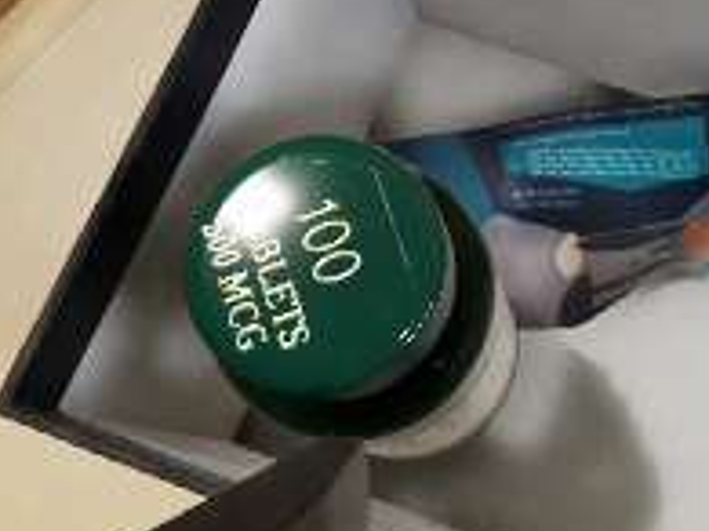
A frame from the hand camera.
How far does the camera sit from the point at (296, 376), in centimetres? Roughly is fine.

From the viewpoint of this photo, the point at (296, 376) is 17 centimetres away.

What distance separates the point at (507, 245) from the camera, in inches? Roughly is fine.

The point at (507, 245) appears at a camera distance of 11 inches.

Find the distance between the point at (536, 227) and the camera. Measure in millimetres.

The range from the camera to the point at (536, 227) is 263 millimetres.

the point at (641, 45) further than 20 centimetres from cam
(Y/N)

Y

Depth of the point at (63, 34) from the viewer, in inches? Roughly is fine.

Seen from the camera, the point at (63, 34) lies at a depth of 12 inches.

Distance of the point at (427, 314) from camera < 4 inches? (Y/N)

N

